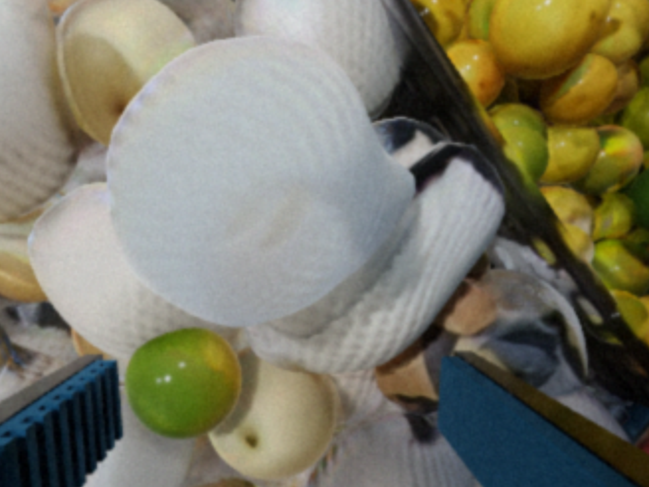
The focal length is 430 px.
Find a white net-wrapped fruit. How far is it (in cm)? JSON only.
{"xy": [202, 183], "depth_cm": 11.8}
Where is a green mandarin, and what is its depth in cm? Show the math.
Location: (196, 359)
Endpoints: (124, 383), (241, 383)
Size in the image = 241 - 124 = 117 px
Actual size: about 5.4 cm
Distance = focal length * actual size / size in the image = 430 * 5.4 / 117 = 19.8 cm
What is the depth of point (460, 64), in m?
0.262
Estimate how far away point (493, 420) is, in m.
0.064
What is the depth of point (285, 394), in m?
0.231
